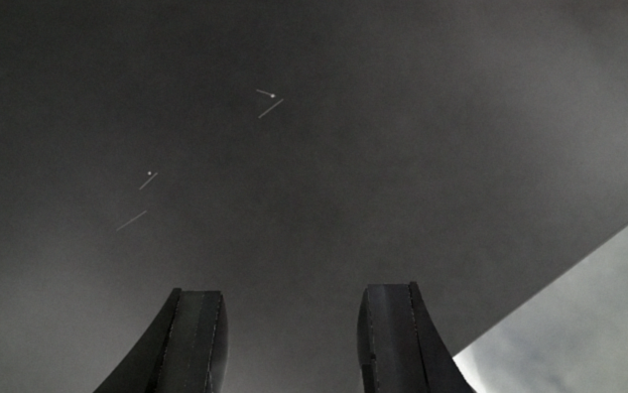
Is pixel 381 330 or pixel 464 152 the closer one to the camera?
pixel 381 330

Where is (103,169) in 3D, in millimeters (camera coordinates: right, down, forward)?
(-103, -13, 255)

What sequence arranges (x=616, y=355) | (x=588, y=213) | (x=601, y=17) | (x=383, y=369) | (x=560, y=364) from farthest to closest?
(x=560, y=364)
(x=616, y=355)
(x=588, y=213)
(x=601, y=17)
(x=383, y=369)

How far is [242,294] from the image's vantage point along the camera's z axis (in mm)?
272

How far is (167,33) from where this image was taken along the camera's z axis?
0.789ft

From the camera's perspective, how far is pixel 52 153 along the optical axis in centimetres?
25.3

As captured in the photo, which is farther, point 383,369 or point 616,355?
point 616,355

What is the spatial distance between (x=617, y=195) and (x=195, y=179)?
210 mm

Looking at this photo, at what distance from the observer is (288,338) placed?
0.279 meters

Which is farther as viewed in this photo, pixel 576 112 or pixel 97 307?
pixel 97 307

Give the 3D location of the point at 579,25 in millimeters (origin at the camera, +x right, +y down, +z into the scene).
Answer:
(123, -79, 242)

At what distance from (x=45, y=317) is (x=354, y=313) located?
0.162 metres

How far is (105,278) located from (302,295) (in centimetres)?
10.1

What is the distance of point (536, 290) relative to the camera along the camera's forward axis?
0.898 feet

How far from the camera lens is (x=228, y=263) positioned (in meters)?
0.268

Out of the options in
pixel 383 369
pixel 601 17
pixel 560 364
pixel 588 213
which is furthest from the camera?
pixel 560 364

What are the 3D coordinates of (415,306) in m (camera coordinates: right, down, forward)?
(0.024, 0.026, 0.123)

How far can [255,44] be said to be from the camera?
0.794 feet

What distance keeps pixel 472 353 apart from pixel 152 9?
0.579 m

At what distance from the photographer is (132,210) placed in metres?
0.261

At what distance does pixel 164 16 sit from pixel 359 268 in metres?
0.153

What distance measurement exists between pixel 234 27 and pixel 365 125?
76mm

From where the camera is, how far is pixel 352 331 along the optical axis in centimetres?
27.8
